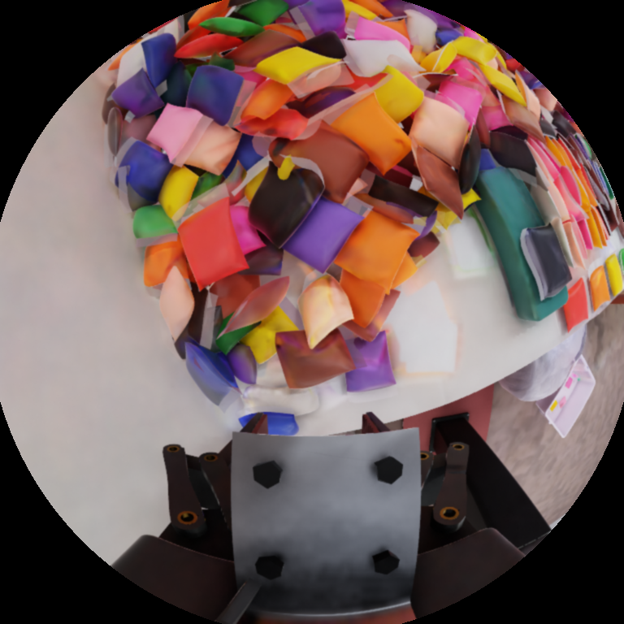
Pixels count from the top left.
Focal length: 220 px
The actual distance between the red bag at <565, 307> and point <372, 522> is close to 31.7 centimeters.
Looking at the black bag at <279, 220> and the peach bag at <319, 306>, the camera sits closer to the black bag.
The real-world distance between the black bag at <279, 220> and point <295, 149> is approximately 5.7 centimeters.
The straight-line distance between the peach bag at <319, 306> and point <321, 483> is 16.6 centimeters.
Measured from the camera, the closer of point <321, 483> and the red bag at <565, 307> is point <321, 483>.
The distance between the camera and point <372, 522> comes out to 2.0 centimeters.
